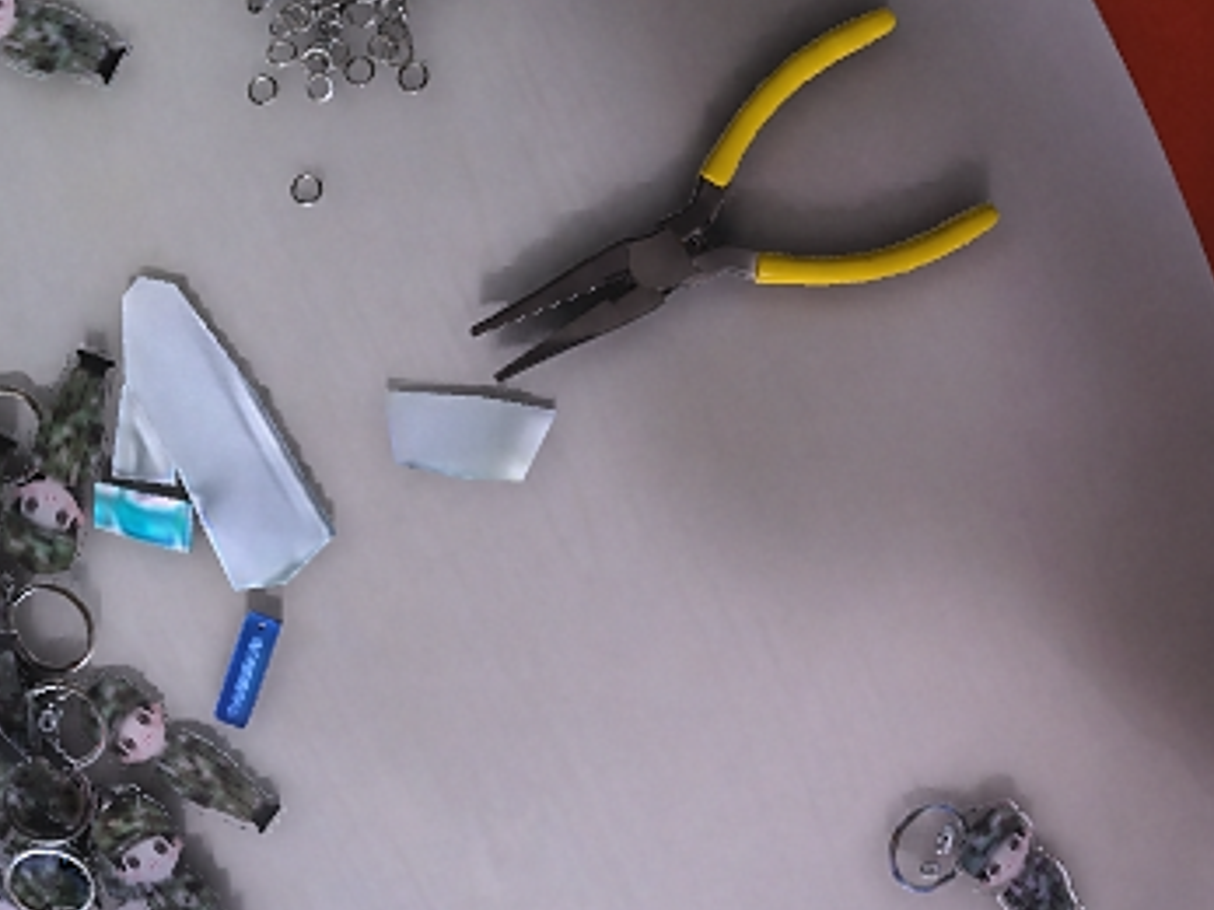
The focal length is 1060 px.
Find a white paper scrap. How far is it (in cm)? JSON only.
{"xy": [491, 425], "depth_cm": 24.4}
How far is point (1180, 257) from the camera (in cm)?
23.8
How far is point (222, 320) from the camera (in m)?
0.25
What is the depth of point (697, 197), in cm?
23.5
